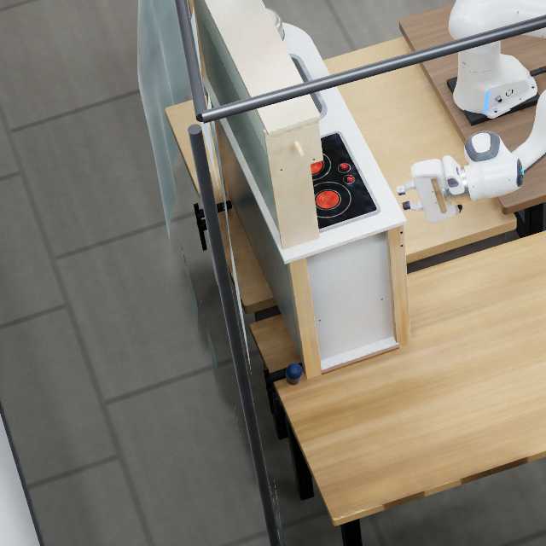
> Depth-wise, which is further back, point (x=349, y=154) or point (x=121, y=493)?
Point (x=121, y=493)
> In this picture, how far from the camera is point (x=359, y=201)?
4.23 meters
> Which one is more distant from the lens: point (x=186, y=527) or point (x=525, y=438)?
Point (x=186, y=527)
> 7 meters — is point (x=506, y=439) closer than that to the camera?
Yes
